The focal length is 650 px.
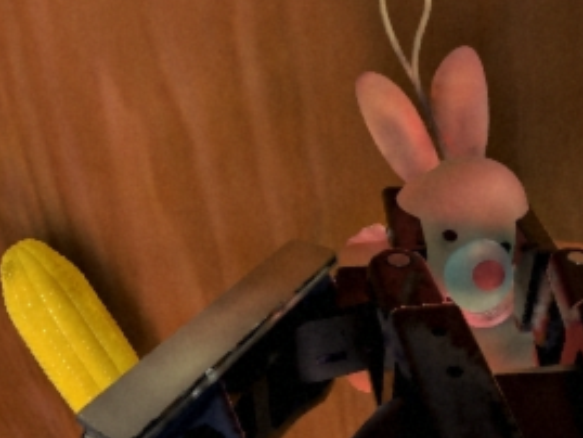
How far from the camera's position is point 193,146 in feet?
0.69

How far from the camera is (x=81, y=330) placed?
0.21 meters

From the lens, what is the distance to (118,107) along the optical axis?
20.6 cm

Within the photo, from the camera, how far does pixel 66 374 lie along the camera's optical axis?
215 millimetres

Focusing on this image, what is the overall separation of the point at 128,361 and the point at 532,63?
173 mm

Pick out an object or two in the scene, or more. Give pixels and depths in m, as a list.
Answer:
- pink toy [462,224]: 0.141 m
- yellow corn toy [44,293]: 0.207 m

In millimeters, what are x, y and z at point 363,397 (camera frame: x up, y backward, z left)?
(-72, -253, -28)

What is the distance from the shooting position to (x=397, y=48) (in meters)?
0.15

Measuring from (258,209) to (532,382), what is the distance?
13.7 cm

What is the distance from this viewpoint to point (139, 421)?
0.08 m

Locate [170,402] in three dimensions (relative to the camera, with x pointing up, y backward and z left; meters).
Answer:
(-0.024, -0.084, 0.017)

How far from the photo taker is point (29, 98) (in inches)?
8.09

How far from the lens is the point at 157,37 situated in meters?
0.20

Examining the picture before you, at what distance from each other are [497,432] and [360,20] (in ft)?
0.47
